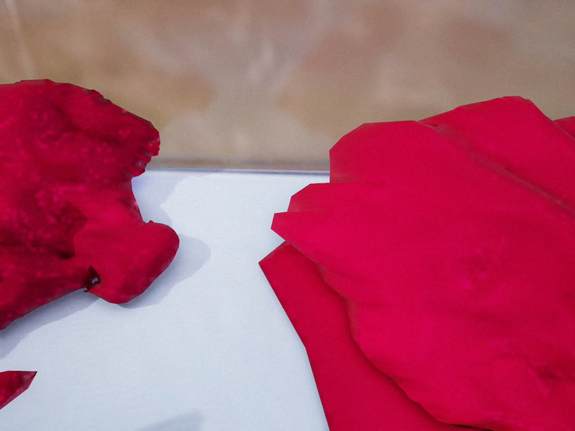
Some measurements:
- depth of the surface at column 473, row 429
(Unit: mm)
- Approximately 235 millimetres.
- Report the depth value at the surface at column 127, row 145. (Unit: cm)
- The depth is 35.9 centimetres.
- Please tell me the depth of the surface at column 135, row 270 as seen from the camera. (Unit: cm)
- Somewhere near 29.0 centimetres.
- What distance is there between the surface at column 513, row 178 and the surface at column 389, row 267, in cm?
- Roughly 7.2 centimetres.
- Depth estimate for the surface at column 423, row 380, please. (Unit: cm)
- It's about 23.5 centimetres away.
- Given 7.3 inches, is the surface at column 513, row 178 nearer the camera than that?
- No.
